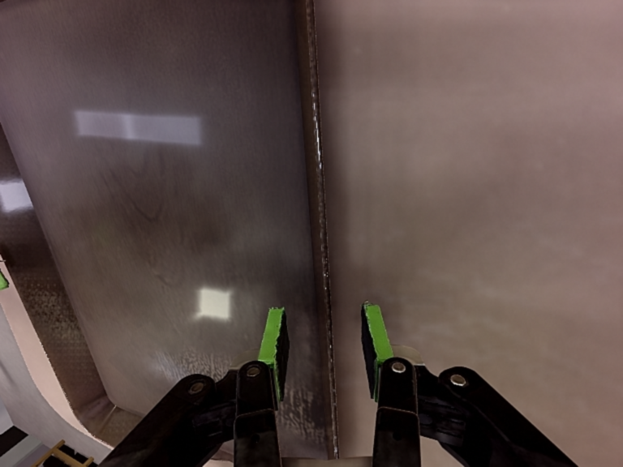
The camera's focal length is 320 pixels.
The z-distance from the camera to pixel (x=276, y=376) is 13 centimeters.
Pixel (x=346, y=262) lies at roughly 17 centimeters from the camera.
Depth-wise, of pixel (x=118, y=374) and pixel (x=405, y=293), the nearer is pixel (x=405, y=293).
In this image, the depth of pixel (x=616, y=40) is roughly 10 centimeters.
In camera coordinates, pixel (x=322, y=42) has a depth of 14 centimeters.
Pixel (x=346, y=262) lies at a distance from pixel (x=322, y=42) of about 10 centimeters.
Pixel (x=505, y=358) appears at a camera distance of 16 centimeters.
